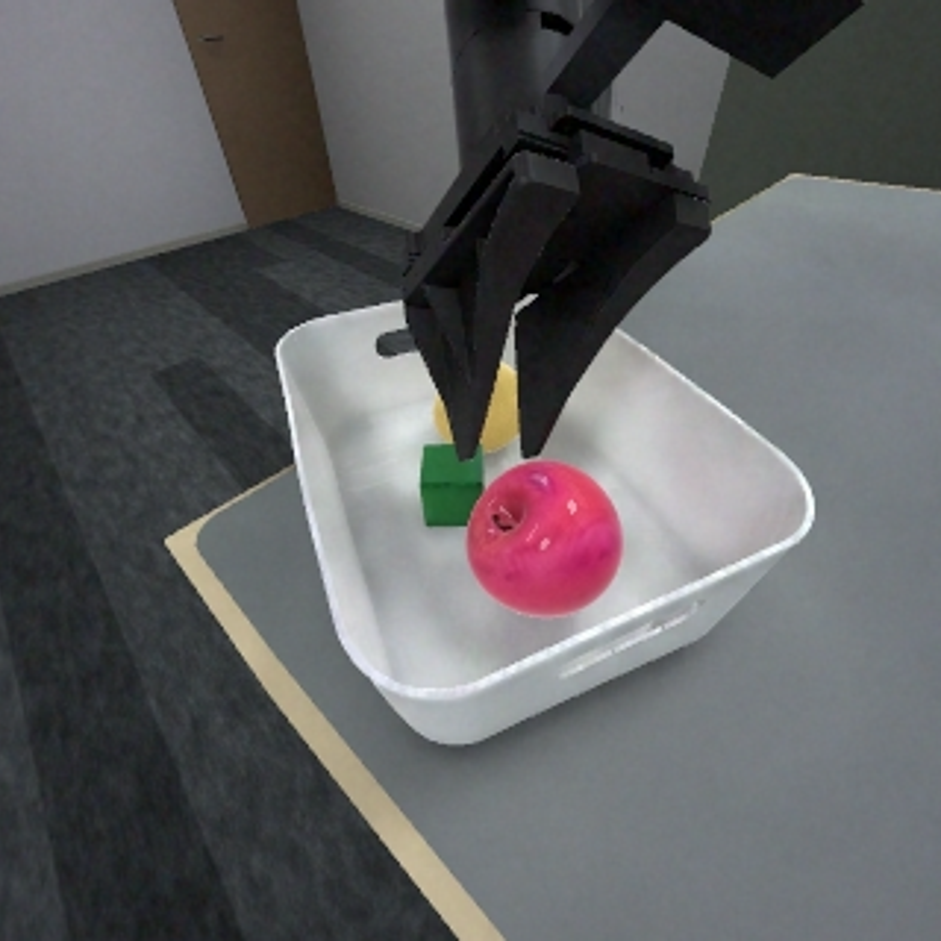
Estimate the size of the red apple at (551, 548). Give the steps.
True size ≈ 7.8 cm
Endpoints: (488, 485), (599, 596)
Size in pixels = √((599 - 488)² + (596 - 485)²) = 157 px
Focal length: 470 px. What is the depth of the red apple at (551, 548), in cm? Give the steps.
Depth = focal length · true size / size in pixels = 470 · 7.8 / 157 = 23.4 cm
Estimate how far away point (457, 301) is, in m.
0.204
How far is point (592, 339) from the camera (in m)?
0.201
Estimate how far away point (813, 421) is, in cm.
37.6
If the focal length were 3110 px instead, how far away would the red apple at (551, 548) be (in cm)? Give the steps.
Depth = focal length · true size / size in pixels = 3110 · 7.8 / 157 = 154.5 cm
